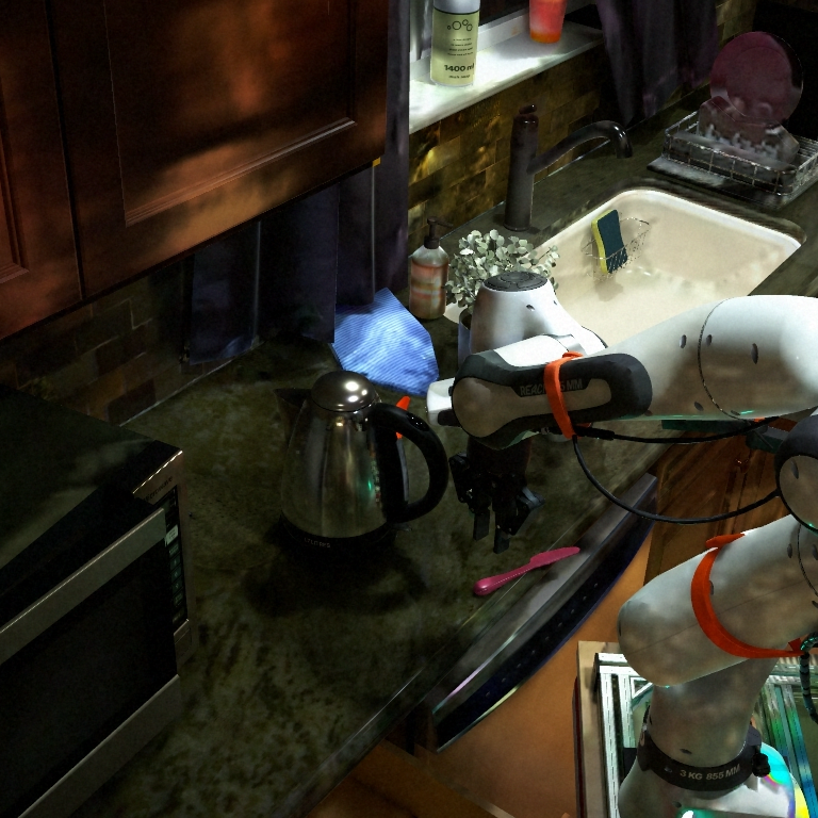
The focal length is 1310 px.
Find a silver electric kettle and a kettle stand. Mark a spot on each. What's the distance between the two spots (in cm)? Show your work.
Silver electric kettle: at (320, 494), depth ≈ 164.2 cm
Kettle stand: at (325, 558), depth ≈ 169.2 cm
Difference in the image plane ≈ 8.6 cm
Depth difference = 169.2 − 164.2 = 5.0 cm
Straight-line distance = √(difference in the image plane² + depth difference²) = √(8.6² + 5.0²) = 9.9 cm
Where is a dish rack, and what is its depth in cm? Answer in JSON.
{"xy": [771, 158], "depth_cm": 276.7}
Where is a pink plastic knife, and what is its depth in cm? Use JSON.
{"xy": [506, 577], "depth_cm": 169.1}
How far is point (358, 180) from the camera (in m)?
2.068
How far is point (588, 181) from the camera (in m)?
2.727
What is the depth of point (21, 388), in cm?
172.6
